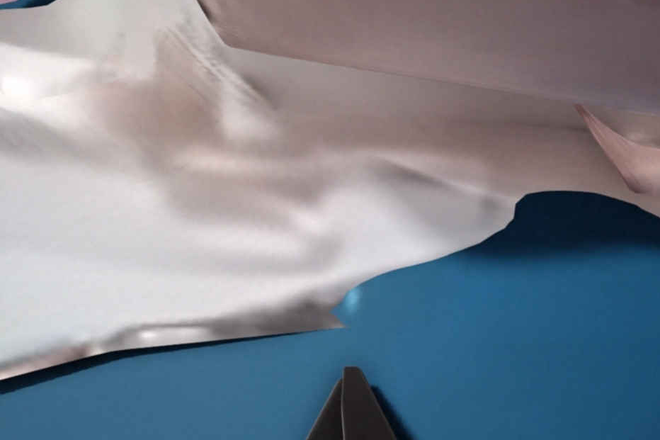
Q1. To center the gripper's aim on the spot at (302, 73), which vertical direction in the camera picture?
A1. Up.

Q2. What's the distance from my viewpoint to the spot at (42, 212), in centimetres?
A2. 12.6 cm.

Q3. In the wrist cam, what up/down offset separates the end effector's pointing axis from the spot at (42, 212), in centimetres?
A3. 2.7 cm up.

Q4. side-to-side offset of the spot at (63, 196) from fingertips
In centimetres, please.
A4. 6.3 cm to the left.

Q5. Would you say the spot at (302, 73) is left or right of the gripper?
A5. Left.

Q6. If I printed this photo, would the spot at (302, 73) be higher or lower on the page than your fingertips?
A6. Higher.

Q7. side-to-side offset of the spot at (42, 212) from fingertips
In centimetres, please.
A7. 6.8 cm to the left.

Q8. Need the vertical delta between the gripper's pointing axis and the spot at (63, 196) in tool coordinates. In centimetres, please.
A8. 3.0 cm up.

